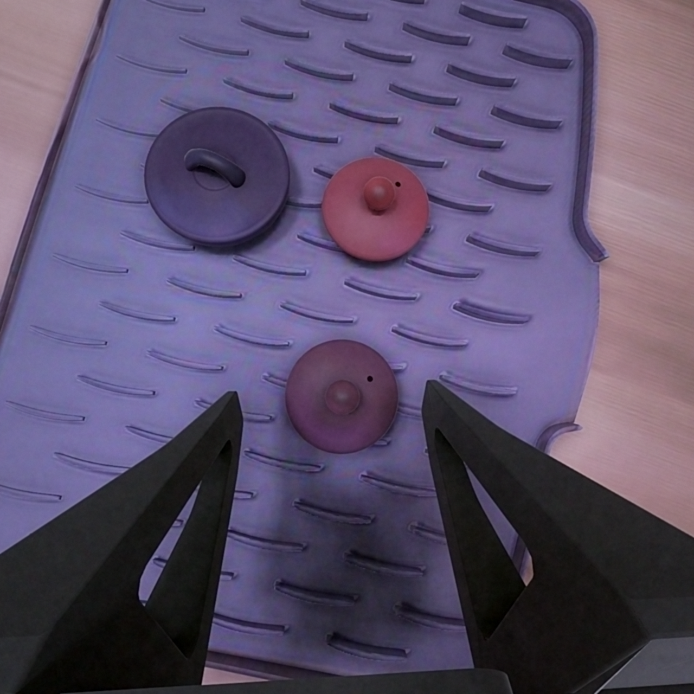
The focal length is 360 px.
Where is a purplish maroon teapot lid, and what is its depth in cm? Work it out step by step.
Pixel: (357, 389)
Endpoints: (341, 339), (341, 454)
Size in pixels = 454 - 339 = 115 px
True size: about 4.5 cm
Distance = focal length * true size / size in pixels = 360 * 4.5 / 115 = 14.1 cm
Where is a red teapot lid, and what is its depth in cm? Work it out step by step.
Pixel: (359, 205)
Endpoints: (321, 209), (429, 209)
Size in pixels = 429 - 321 = 108 px
True size: about 4.5 cm
Distance = focal length * true size / size in pixels = 360 * 4.5 / 108 = 15.0 cm
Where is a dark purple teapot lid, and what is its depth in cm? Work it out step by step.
Pixel: (194, 180)
Endpoints: (143, 176), (290, 176)
Size in pixels = 290 - 143 = 147 px
True size: about 5.9 cm
Distance = focal length * true size / size in pixels = 360 * 5.9 / 147 = 14.4 cm
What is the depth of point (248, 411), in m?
0.155
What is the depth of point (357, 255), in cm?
15.2
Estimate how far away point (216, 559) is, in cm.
9.3
